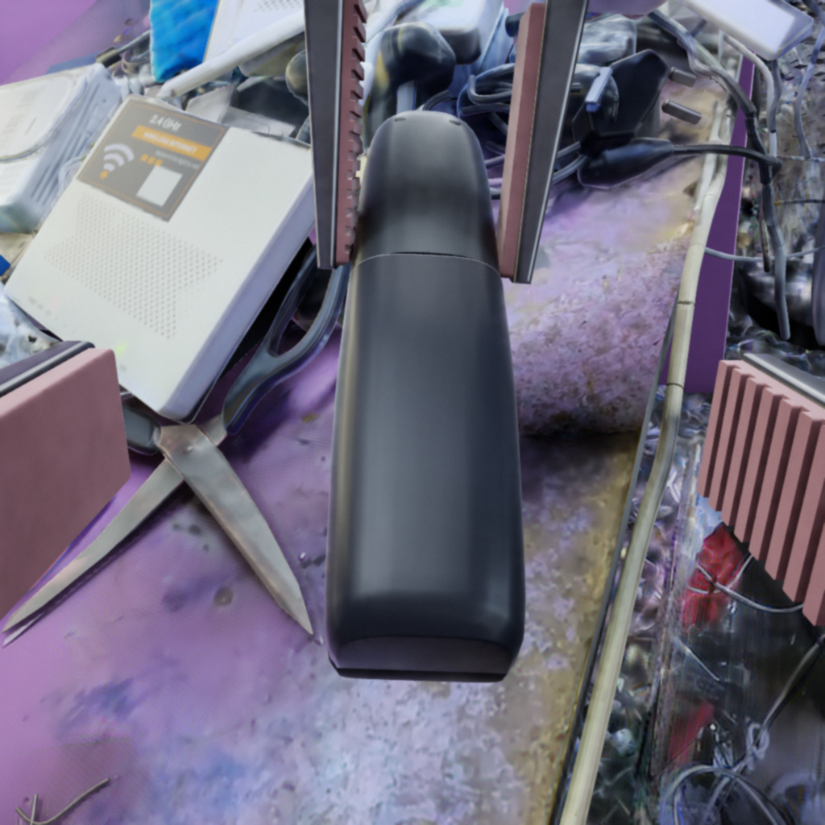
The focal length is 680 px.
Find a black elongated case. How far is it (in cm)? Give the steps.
Pixel: (419, 466)
Endpoints: (331, 459), (520, 465)
Apparent span = √((520 − 331)² + (465 − 459)²) = 189 px
True span ≈ 3.3 cm
Depth = focal length × true span / apparent span = 680 × 3.3 / 189 = 11.9 cm
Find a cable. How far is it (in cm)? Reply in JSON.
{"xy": [750, 121], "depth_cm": 36.3}
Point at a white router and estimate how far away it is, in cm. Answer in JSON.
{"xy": [126, 246], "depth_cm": 35.1}
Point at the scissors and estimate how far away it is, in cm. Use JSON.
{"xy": [179, 447], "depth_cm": 32.0}
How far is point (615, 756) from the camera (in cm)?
112.1
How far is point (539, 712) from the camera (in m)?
0.22
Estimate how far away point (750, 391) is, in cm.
8.3
